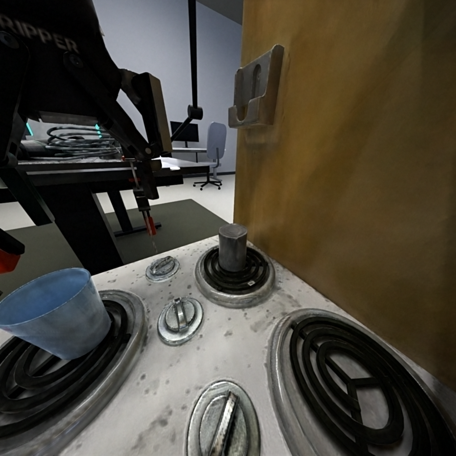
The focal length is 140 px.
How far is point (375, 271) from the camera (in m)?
0.149
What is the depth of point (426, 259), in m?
0.119
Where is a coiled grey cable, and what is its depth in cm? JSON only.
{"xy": [96, 148], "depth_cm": 29.7}
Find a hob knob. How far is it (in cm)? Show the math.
Position in the image: (213, 436)
Endpoints: (199, 422), (246, 422)
Apparent size = 246 - 199 = 47 px
True size ≈ 3.3 cm
Depth = focal length × true size / apparent size = 140 × 3.3 / 47 = 9.8 cm
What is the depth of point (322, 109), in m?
0.152
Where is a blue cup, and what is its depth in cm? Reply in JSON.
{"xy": [48, 314], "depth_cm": 9.3}
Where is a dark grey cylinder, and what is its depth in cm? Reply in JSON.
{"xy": [232, 239], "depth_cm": 18.7}
